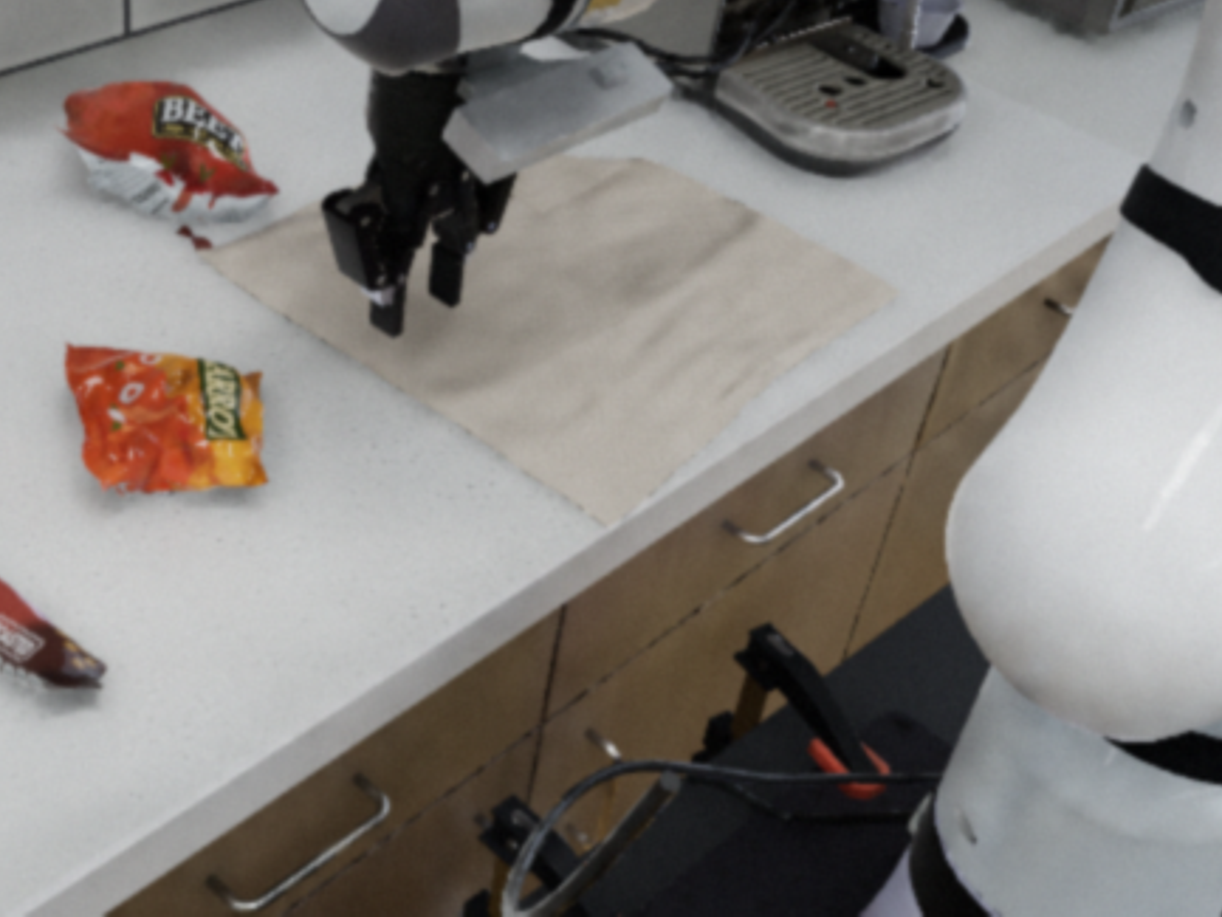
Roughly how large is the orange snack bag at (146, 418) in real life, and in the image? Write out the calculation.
Physical size ≈ 9.6 cm
Endpoints: (81, 418), (261, 418)
Apparent size = 261 − 81 = 180 px
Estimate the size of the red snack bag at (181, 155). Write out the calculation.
Physical size ≈ 15.4 cm
Endpoints: (65, 100), (270, 198)
Apparent size = √((270 − 65)² + (198 − 100)²) = 227 px
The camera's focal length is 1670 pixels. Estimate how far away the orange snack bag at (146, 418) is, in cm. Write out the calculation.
Distance = focal length × physical size / apparent size = 1670 × 9.6 / 180 = 89.1 cm
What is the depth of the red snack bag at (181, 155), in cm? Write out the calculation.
Distance = focal length × physical size / apparent size = 1670 × 15.4 / 227 = 113.3 cm
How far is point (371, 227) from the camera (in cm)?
89.7
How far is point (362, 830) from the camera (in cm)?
88.7
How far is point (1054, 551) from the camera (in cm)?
45.4
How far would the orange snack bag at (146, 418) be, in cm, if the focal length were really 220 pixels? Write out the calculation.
Distance = focal length × physical size / apparent size = 220 × 9.6 / 180 = 11.7 cm
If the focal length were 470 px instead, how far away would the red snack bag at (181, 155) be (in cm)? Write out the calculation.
Distance = focal length × physical size / apparent size = 470 × 15.4 / 227 = 31.9 cm
